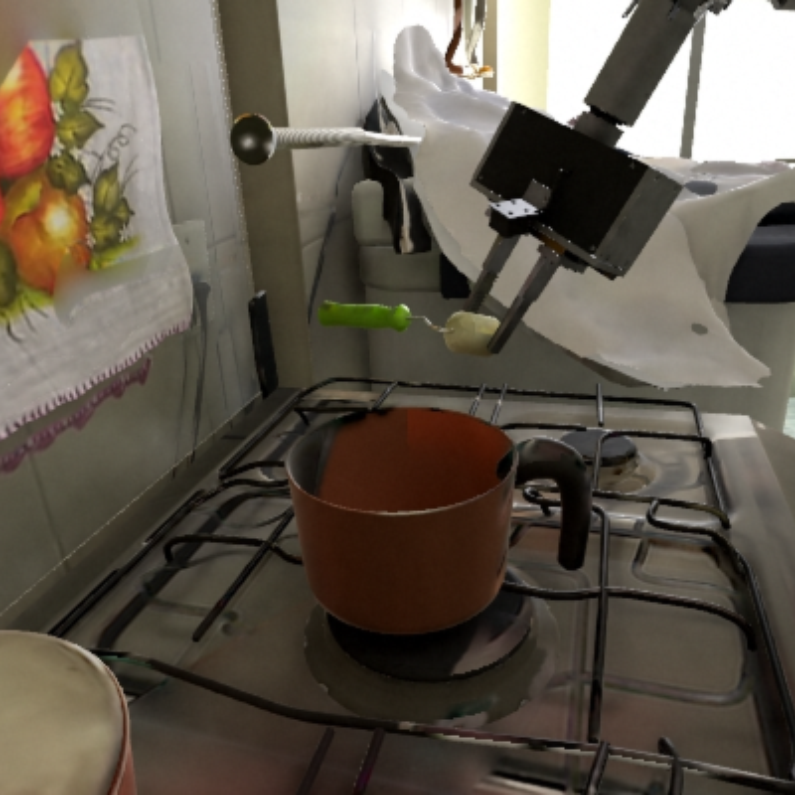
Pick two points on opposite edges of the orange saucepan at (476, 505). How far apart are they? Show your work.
Actual size ≈ 18.1 cm
Edge pixels: (300, 540), (592, 483)
Size in pixels = sqrt((592 - 300)^2 + (540 - 483)^2) = 298 px
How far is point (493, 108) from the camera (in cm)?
107.2
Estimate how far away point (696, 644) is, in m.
0.45
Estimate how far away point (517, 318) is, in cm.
59.3
